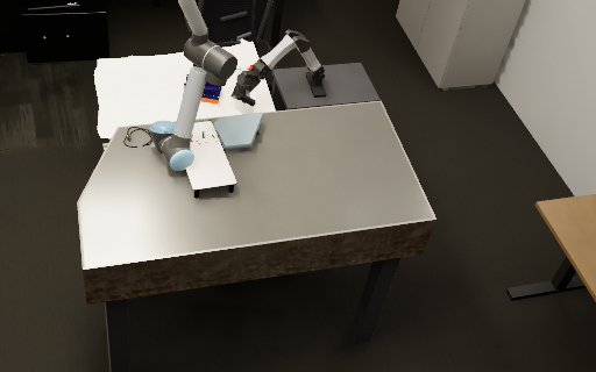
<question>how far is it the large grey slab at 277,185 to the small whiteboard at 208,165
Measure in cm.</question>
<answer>32</answer>
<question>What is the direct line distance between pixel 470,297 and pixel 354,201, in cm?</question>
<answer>142</answer>
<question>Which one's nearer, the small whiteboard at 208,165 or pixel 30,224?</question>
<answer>small whiteboard at 208,165</answer>
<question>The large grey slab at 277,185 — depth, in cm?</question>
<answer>351</answer>
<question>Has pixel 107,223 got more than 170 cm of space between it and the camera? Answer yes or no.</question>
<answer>yes</answer>
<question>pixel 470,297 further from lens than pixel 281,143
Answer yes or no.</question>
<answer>yes</answer>
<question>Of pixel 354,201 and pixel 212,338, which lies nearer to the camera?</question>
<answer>pixel 354,201</answer>
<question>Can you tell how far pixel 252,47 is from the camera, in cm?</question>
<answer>446</answer>
